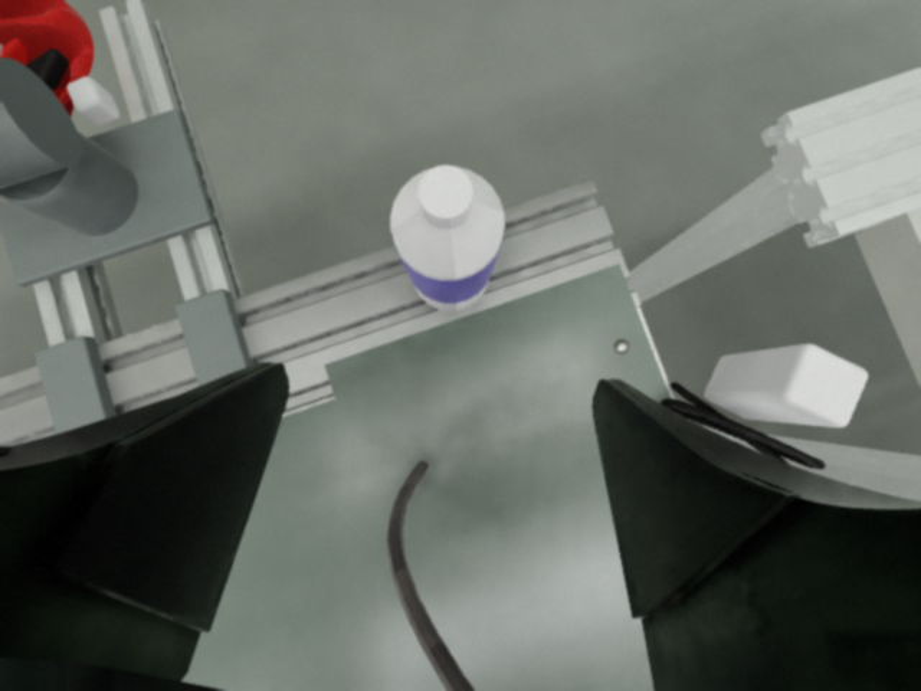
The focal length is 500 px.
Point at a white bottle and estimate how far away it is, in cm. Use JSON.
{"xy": [459, 239], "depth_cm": 20.3}
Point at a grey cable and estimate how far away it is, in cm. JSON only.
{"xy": [436, 649], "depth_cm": 16.4}
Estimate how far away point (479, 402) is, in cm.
31.3
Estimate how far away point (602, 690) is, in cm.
29.7
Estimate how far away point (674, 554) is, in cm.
9.7
